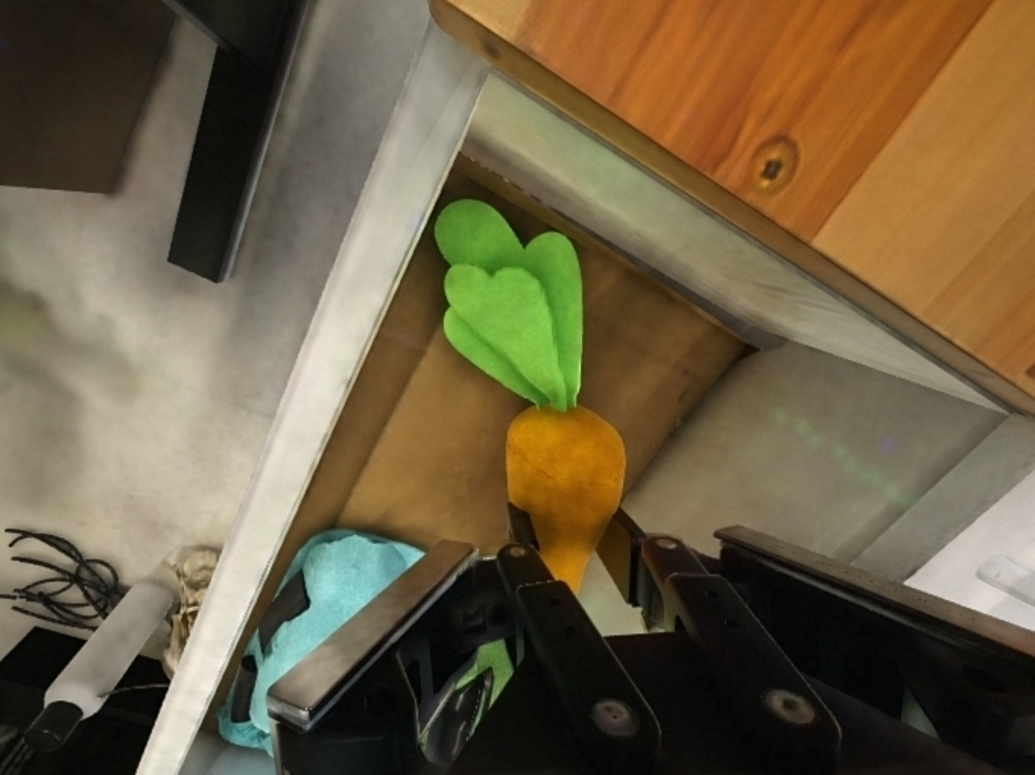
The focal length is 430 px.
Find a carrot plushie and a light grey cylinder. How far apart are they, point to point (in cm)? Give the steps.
Carrot plushie: pixel (515, 289), depth ≈ 13.1 cm
Light grey cylinder: pixel (73, 681), depth ≈ 63.4 cm
Difference across the image ≈ 73.9 cm
Depth difference = 63.4 − 13.1 = 50.3 cm
Total distance = √(difference across the image² + depth difference²) = √(73.9² + 50.3²) = 89.4 cm
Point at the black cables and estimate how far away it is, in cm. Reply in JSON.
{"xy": [50, 602], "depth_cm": 81.0}
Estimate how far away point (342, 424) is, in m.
0.17
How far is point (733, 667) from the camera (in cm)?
7.0
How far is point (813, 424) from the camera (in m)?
0.15
